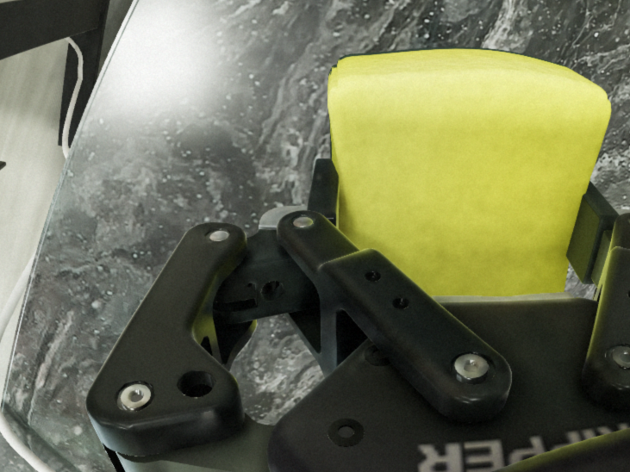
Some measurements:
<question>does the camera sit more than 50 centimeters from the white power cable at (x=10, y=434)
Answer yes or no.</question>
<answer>no</answer>
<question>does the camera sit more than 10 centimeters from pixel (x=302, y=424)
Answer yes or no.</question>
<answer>no</answer>
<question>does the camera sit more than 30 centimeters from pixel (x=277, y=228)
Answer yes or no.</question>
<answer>no</answer>
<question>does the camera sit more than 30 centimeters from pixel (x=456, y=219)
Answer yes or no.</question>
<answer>no</answer>
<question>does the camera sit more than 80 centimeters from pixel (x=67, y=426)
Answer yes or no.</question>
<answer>no</answer>
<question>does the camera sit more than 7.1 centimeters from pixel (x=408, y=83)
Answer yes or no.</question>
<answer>yes</answer>
